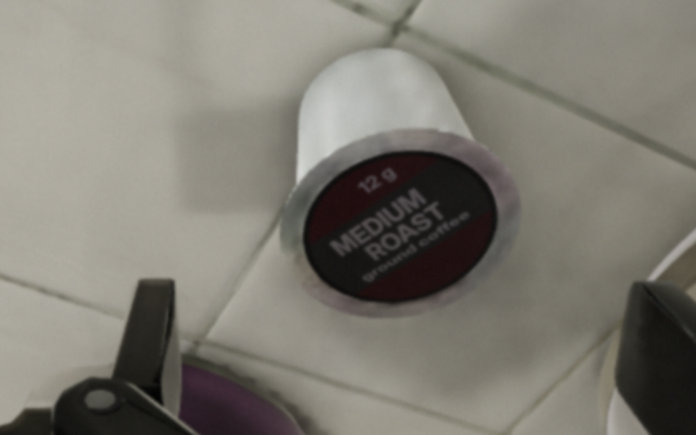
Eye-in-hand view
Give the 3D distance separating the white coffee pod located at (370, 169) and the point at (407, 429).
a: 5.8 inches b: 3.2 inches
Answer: a
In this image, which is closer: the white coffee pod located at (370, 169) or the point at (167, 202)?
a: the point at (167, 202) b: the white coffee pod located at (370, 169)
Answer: b
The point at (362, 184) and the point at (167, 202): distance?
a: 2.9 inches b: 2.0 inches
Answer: a
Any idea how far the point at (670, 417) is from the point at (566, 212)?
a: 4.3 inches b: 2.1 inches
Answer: a
